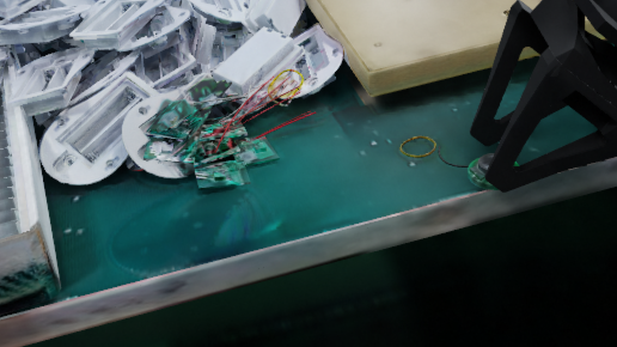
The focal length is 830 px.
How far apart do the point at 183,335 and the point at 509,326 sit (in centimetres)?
54.9

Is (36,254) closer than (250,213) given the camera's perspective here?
Yes

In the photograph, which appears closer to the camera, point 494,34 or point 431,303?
point 494,34

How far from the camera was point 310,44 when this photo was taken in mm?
593

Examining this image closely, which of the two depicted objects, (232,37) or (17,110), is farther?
(232,37)

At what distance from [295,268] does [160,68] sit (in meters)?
0.181

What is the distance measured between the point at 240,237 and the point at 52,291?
9.9 centimetres

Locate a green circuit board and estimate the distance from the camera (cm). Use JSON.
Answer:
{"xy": [250, 154], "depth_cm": 50.1}

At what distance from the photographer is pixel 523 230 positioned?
1564 millimetres

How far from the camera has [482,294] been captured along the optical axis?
1.435 metres

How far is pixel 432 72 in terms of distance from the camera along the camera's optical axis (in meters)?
0.519

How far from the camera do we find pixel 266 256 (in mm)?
435

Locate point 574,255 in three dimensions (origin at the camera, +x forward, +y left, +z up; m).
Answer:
(1.493, -0.476, -0.146)

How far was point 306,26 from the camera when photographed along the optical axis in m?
0.631

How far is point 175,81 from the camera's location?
1.762 ft

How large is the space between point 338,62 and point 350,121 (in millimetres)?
39

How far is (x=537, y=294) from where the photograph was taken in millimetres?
1422

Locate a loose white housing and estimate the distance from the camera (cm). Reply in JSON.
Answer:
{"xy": [116, 25], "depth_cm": 55.4}

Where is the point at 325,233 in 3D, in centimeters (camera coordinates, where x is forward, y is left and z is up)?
(43.9, -0.9, -3.2)
